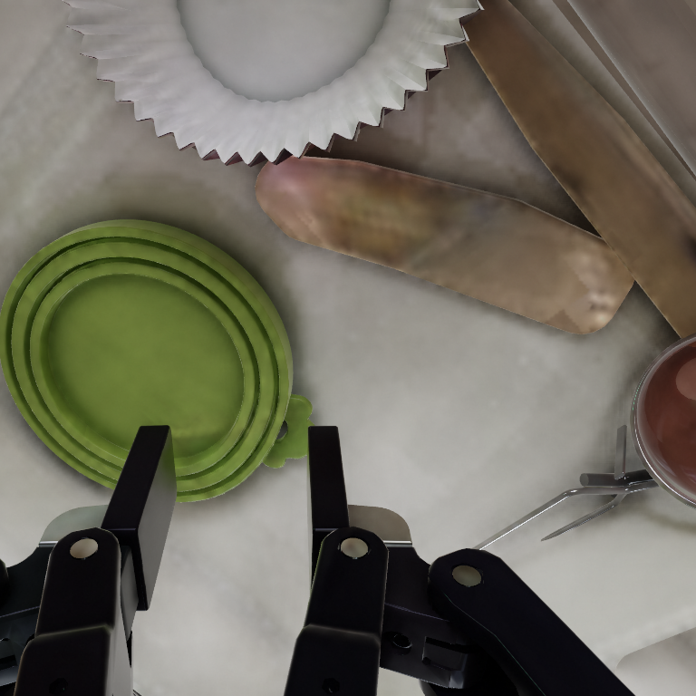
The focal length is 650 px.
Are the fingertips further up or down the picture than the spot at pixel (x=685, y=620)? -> up
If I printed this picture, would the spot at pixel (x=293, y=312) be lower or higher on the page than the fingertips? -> higher
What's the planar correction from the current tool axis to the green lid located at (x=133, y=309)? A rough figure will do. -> left 0.03 metres, then up 0.02 metres
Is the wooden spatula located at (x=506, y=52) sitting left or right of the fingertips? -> right
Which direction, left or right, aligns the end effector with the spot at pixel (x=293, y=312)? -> right
